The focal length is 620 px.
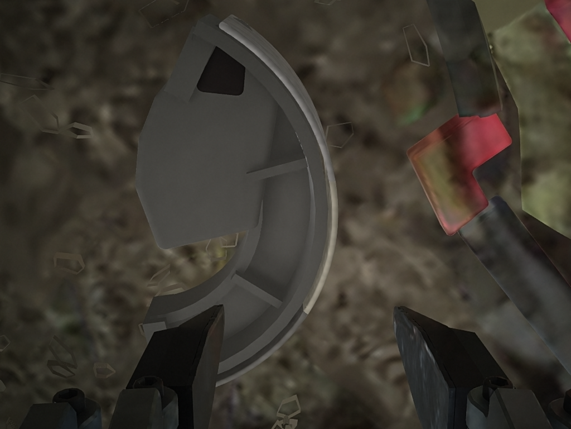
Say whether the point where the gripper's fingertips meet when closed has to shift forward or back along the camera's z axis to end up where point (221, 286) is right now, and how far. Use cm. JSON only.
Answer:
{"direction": "forward", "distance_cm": 3.8}

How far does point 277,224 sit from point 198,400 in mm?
95

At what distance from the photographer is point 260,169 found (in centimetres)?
19.7

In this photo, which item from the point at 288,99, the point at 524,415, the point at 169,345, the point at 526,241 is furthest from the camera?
the point at 526,241

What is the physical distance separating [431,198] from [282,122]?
5.5cm

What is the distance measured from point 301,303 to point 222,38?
89mm

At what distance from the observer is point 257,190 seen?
20.1cm

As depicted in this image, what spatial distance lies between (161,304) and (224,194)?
0.05 meters

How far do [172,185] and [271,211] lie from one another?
1.34 inches

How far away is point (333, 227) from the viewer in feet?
0.64

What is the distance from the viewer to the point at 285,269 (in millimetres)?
217

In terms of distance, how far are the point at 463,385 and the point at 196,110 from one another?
11.6 cm

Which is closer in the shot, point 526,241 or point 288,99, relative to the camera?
point 288,99

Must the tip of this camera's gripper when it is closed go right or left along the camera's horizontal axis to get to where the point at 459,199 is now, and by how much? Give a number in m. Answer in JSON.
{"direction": "right", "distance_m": 0.050}

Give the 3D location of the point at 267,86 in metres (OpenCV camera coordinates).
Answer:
(-0.005, -0.038, 0.182)

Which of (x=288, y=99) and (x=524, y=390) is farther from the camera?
(x=288, y=99)

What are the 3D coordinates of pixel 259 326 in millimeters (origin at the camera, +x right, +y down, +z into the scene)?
(-9, 39, 218)

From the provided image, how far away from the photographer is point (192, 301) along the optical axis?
220 millimetres

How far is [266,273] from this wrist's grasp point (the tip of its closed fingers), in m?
0.04

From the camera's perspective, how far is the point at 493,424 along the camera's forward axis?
0.10 metres

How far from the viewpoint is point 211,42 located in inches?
6.99

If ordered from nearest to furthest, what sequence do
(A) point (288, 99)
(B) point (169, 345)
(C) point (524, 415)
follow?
(C) point (524, 415) → (B) point (169, 345) → (A) point (288, 99)

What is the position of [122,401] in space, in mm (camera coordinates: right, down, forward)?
(-25, 29, 95)

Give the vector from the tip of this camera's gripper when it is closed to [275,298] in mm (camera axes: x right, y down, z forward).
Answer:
(-10, 0, 37)

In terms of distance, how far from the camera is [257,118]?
0.19m

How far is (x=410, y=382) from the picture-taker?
0.499ft

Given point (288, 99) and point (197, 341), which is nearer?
point (197, 341)
